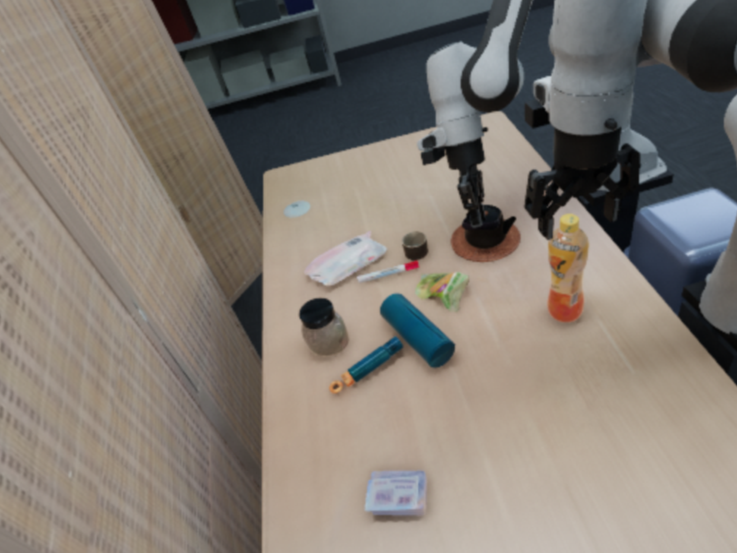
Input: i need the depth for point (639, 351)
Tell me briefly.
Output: I'd say 0.897 m.
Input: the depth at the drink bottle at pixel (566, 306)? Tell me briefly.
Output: I'd say 0.943 m.
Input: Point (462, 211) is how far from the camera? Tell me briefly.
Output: 1.313 m.
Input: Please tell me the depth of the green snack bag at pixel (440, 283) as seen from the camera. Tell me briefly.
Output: It's roughly 1.090 m from the lens.
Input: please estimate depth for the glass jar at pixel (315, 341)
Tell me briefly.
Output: The glass jar at pixel (315, 341) sits about 1.011 m away.
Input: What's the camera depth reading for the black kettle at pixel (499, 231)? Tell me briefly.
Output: I'd estimate 1.148 m.
